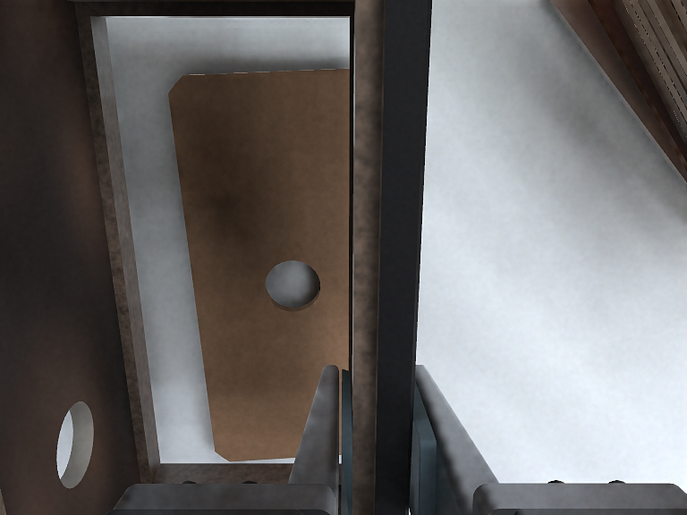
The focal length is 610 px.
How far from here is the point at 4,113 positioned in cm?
15.6

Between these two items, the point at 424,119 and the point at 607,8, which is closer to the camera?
the point at 424,119

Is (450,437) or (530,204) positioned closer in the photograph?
(450,437)

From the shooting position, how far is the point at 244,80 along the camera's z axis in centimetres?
25.2

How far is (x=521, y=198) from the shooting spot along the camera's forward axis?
282mm

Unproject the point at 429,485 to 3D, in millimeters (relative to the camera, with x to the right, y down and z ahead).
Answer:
(16, 41, 109)

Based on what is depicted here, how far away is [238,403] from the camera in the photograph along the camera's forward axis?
304mm

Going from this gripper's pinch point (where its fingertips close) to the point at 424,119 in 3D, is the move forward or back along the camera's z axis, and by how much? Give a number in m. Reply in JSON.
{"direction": "back", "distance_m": 0.053}

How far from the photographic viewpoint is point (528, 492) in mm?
75

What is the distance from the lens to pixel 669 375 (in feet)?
1.044

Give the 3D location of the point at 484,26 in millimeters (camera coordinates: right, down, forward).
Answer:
(59, -97, 255)

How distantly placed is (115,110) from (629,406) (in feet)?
0.948

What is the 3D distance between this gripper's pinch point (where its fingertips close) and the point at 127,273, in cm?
12.5

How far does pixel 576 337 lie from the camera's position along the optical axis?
1.009 ft

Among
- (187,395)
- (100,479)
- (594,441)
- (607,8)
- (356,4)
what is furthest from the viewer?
(594,441)

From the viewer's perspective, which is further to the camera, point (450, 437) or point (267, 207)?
point (267, 207)

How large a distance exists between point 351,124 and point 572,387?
0.642ft

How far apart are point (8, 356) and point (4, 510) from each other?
0.124 feet

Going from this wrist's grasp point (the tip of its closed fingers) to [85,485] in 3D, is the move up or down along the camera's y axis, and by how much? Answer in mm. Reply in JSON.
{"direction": "down", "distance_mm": 39}

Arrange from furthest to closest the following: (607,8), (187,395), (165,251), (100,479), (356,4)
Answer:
(187,395) → (165,251) → (607,8) → (100,479) → (356,4)

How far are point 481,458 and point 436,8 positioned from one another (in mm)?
205

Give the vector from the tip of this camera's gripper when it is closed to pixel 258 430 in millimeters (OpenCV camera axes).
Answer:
(-51, 50, 158)

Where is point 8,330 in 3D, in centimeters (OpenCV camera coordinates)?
(-8.8, 1.9, 15.8)

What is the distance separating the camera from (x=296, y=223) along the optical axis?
274mm

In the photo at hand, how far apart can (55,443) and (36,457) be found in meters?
0.012

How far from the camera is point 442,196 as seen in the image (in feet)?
0.916
